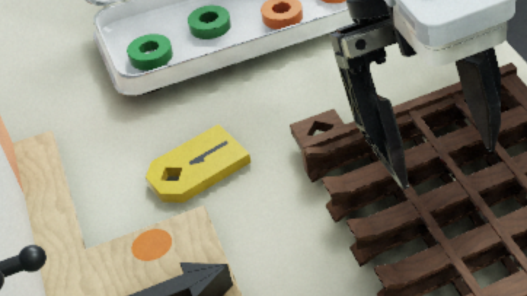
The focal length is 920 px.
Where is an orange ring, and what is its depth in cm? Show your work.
Position in the image: (277, 19)
Opposite edges: (260, 12), (302, 12)
Size in pixels = 302 - 260 = 42 px
True size ~ 3.0 cm
Distance from the camera = focal length * true size / size in pixels = 920 * 3.0 / 42 = 65.7 cm
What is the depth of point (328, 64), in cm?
63.3
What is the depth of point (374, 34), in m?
0.442
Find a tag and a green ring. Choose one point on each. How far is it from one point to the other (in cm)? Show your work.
Tag: pixel (207, 164), depth ~ 55.4 cm
Green ring: pixel (214, 26), depth ~ 64.7 cm
Difference across the image ~ 8.8 cm
Depth difference = 64.7 - 55.4 = 9.3 cm
Straight-line distance = sqrt(difference across the image**2 + depth difference**2) = sqrt(8.8**2 + 9.3**2) = 12.8 cm
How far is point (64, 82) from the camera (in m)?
0.632
